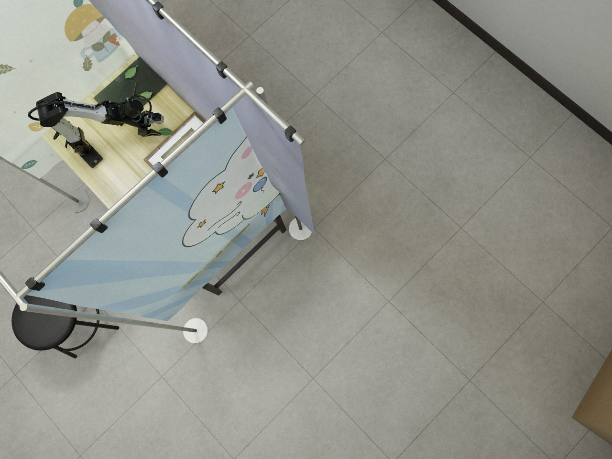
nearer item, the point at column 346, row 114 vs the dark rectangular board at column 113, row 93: dark rectangular board at column 113, row 93
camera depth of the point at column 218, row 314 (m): 3.04
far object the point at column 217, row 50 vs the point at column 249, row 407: point at column 217, row 50
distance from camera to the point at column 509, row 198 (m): 3.09
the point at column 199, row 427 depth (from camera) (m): 2.91
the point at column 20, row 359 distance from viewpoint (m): 3.04
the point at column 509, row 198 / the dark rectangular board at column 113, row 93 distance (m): 2.23
